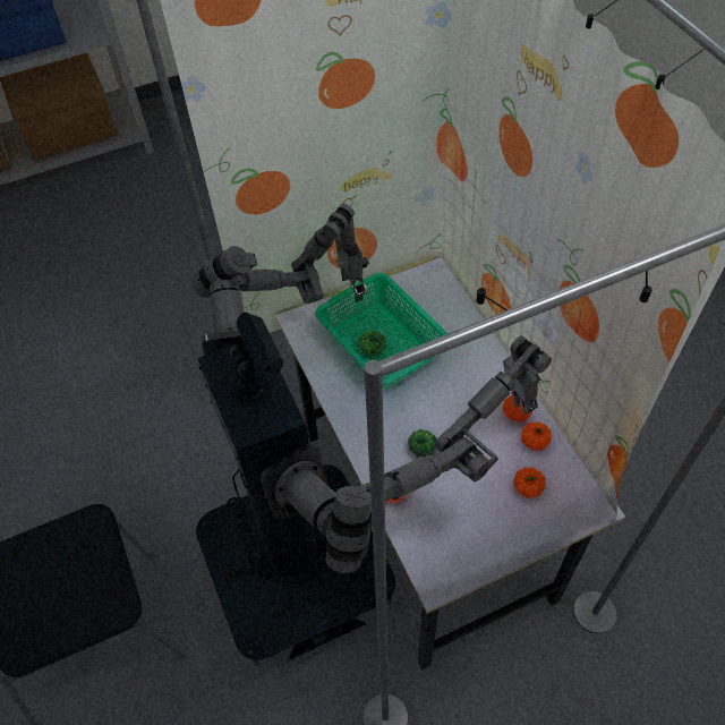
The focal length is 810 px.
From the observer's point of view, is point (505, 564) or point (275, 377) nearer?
point (275, 377)

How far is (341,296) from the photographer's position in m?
2.467

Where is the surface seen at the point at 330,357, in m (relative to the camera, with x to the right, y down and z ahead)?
(-0.098, -0.015, 2.467)

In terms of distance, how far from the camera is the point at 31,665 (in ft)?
7.350

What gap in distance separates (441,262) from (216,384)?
1.090 metres

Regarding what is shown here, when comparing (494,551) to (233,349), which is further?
(494,551)

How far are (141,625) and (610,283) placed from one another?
1837 mm

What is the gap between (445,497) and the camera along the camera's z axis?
2188mm

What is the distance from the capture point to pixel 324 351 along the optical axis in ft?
8.137

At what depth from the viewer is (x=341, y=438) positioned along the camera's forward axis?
2.303m

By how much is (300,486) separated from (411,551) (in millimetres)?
512

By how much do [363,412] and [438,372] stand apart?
26.5 cm

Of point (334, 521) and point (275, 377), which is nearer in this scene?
point (334, 521)

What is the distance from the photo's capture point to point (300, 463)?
1.754 metres

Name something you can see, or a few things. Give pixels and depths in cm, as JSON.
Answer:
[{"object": "green plastic basket", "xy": [381, 280], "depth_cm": 251.9}, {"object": "orange pumpkin", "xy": [530, 434], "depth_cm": 223.2}, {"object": "chair", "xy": [83, 556], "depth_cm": 241.4}, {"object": "green pumpkin", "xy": [374, 346], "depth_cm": 241.9}]

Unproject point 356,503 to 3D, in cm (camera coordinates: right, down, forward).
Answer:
(-1.2, 27.7, 159.6)

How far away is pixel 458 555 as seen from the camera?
6.871 feet

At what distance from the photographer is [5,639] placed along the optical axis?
2.280 m
